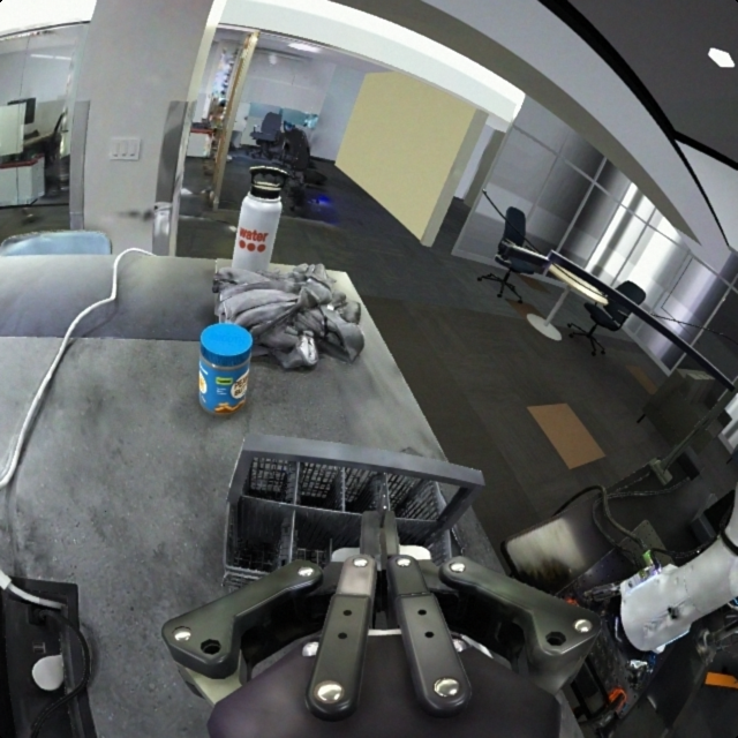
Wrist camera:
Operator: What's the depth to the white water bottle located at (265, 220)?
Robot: 0.704 m
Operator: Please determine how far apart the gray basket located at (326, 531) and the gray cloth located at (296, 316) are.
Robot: 0.415 m
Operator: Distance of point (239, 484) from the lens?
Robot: 0.277 m
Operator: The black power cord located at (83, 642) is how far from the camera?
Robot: 0.203 m
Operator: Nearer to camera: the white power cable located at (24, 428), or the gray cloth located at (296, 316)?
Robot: The white power cable
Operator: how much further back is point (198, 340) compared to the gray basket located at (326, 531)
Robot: 0.264 m
